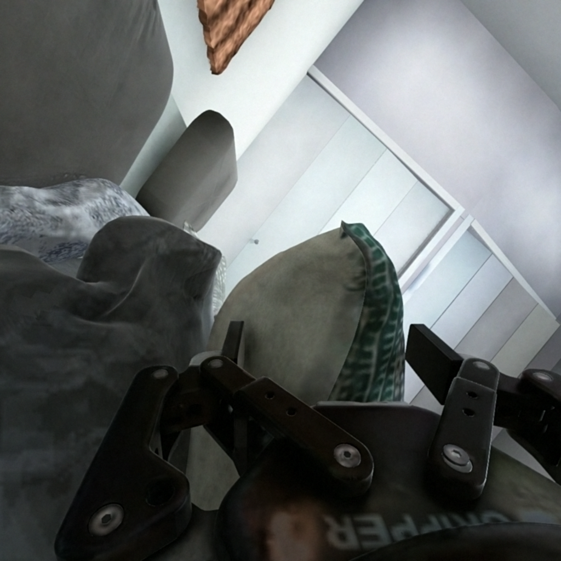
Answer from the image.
Please report how much more distance separates the camera from the surface at (189, 77) than from the surface at (257, 273). In mm, please. Just the number.
=> 791
Please report how much more distance separates the camera from the surface at (195, 228) than from the surface at (135, 233). In mm, please. Just the number.
=> 979
Please report how much more distance separates the camera from the surface at (226, 192) than from the surface at (151, 170). In mm, please. Just the number.
=> 381
Camera-to-surface at (556, 485) range? In mm, please. Just the number.
=> 71
I'm wondering how far the surface at (556, 485) is from the surface at (257, 273). In mm, please. Just the number.
=> 145
